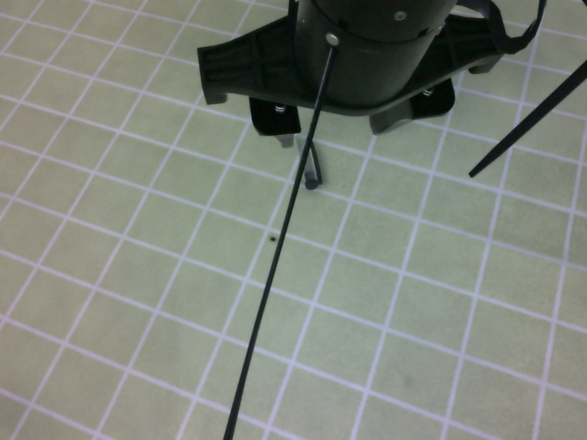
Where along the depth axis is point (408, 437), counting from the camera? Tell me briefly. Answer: About 11.0 inches.
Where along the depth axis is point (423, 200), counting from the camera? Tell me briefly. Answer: About 13.5 inches.
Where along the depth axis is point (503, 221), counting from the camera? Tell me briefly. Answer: About 13.0 inches.
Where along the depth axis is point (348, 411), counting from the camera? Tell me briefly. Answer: About 11.4 inches.
